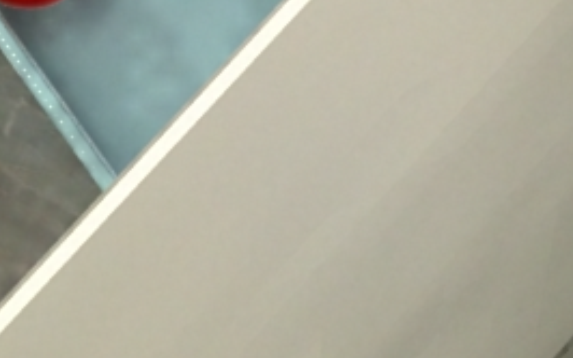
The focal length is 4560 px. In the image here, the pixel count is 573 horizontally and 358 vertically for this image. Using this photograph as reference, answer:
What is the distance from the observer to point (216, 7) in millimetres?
2495

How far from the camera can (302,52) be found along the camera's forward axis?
1.560m

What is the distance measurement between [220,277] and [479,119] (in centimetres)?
23.7

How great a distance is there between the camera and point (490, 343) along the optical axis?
231.2cm

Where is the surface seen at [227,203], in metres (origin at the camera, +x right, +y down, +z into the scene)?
(-0.021, 0.009, 1.624)

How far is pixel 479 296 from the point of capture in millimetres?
2194

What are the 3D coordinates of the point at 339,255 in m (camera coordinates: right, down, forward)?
(0.021, 0.031, 1.854)

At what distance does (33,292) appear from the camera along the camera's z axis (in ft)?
4.871

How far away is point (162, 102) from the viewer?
8.130 feet

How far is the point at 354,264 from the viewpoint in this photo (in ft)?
6.209

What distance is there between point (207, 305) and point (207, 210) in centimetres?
11.4

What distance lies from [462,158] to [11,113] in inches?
23.36

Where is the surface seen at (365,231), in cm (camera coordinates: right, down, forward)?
(3.2, 2.2, 186.5)

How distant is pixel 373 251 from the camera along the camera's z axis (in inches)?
75.11

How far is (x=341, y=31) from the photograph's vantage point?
158.6 cm
